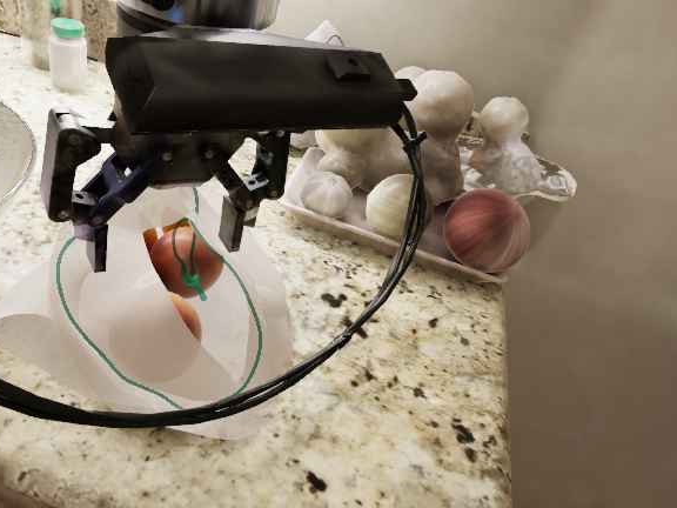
Find the distance between the spot at pixel (522, 442) and the camera. Reply in plain English.
=> 115.9 cm.
How far is the spot at pixel (587, 325) from where the picture was taken? Reply in plain English.
=> Depth: 97.8 cm.
which is deeper the small jar located at (67, 78) or the red onion located at (478, 235)
Reply in plain English.
=> The small jar.
distance camera the garlic bulb located at (323, 193)
Reply in plain English.
=> 62.4 cm.
Would the spot at pixel (536, 41) be farther from the viewpoint than the spot at pixel (399, 316)? Write 1 for yes and 0 for no.
=> 1
For the spot at pixel (139, 126) and the spot at pixel (354, 14), whose distance to the camera is larger? Reply in plain English.
=> The spot at pixel (354, 14), it's more distant.
How far off is the small jar located at (67, 78) from the garlic bulb located at (323, 193)? Reply in plain English.
=> Roughly 42.3 cm in a straight line.
